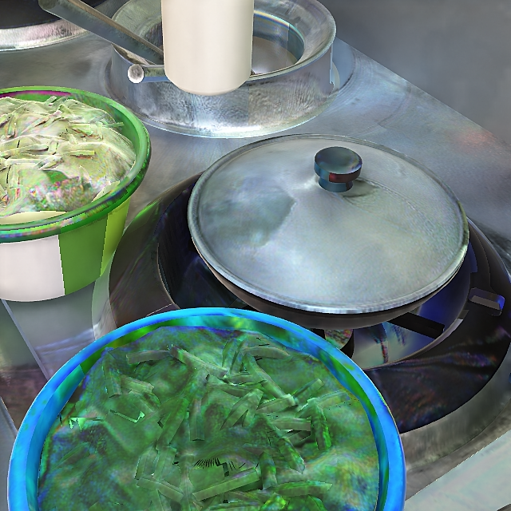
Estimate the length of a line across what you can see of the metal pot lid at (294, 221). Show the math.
True span ≈ 24.6 cm
Opposite edges: (187, 214), (468, 233)
Span in pixels = √((468 − 187)² + (233 − 214)²) = 282 px
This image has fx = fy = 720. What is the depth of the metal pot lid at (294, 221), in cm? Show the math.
Depth = focal length × true span / span in pixels = 720 × 24.6 / 282 = 62.8 cm
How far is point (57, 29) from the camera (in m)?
1.100
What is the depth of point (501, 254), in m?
0.772
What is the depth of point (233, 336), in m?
0.517
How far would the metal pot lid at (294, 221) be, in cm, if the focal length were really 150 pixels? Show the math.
Depth = focal length × true span / span in pixels = 150 × 24.6 / 282 = 13.1 cm
